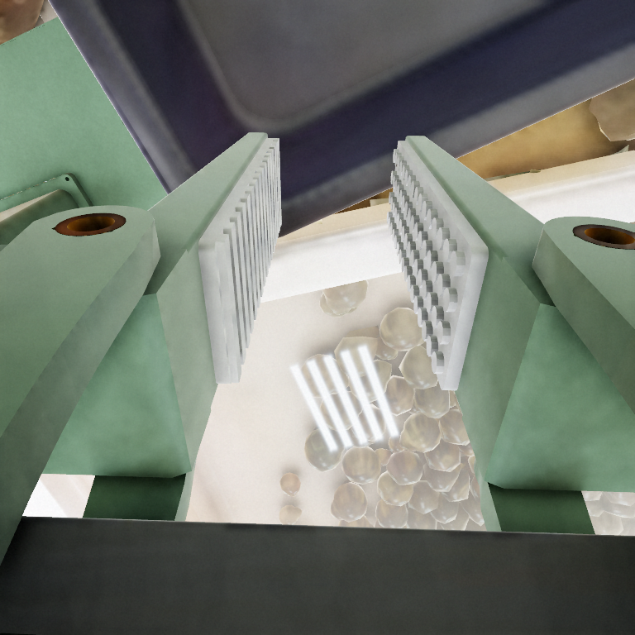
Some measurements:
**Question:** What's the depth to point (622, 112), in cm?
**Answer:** around 19.8 cm

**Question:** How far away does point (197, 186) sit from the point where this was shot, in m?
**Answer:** around 0.068 m

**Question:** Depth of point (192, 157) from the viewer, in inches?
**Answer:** around 6.4 in

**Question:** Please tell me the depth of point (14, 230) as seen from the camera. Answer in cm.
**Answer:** around 59.3 cm

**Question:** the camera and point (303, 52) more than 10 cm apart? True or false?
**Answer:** true

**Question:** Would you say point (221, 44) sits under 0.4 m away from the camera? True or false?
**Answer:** true

